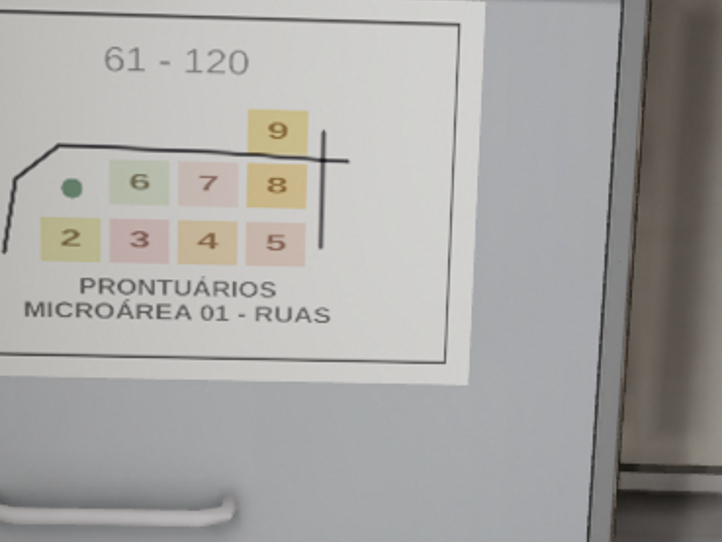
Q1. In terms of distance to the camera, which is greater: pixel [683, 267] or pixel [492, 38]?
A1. pixel [683, 267]

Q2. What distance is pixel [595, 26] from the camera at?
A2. about 120 cm

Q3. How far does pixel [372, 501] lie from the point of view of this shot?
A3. about 127 cm

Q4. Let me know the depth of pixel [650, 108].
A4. about 137 cm

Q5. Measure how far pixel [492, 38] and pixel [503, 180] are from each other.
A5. about 7 cm

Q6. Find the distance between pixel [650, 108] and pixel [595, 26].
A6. about 18 cm

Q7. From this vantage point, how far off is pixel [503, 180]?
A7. about 122 cm

